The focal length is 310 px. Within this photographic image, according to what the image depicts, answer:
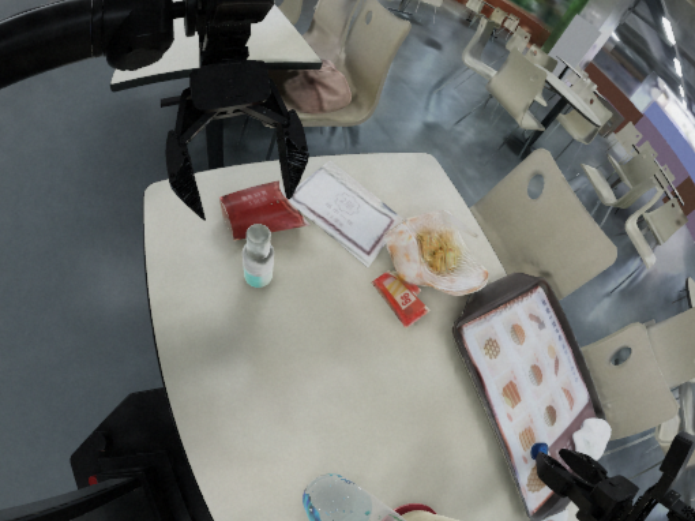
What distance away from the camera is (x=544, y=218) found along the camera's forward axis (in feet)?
2.19

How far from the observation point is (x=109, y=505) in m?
0.29

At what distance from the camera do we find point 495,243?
82.0 centimetres

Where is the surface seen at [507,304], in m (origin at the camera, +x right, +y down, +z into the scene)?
(0.288, 0.080, 0.495)

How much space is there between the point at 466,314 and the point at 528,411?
20.7cm

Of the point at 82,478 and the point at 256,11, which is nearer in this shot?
the point at 256,11

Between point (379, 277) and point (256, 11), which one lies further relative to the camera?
point (379, 277)

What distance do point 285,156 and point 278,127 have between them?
0.121 feet

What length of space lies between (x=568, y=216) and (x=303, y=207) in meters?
0.63

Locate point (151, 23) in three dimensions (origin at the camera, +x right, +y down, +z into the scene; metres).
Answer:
(-0.184, -0.223, 0.185)

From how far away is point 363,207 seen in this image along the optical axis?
511 millimetres

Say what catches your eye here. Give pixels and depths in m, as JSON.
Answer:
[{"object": "red packet", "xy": [394, 289], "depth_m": 0.444}, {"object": "brown serving tray", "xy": [510, 292], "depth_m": 0.489}, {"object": "chair", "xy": [367, 83], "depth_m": 1.123}, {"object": "small bottle", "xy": [254, 276], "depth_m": 0.368}, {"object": "paper food bag", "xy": [402, 242], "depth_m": 0.433}]

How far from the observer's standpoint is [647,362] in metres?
0.44

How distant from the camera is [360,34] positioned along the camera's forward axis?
106.0cm

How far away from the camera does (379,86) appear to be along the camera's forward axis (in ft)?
3.44

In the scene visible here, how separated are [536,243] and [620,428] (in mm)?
597

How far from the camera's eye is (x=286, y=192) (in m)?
0.33

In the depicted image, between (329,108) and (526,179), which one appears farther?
(329,108)
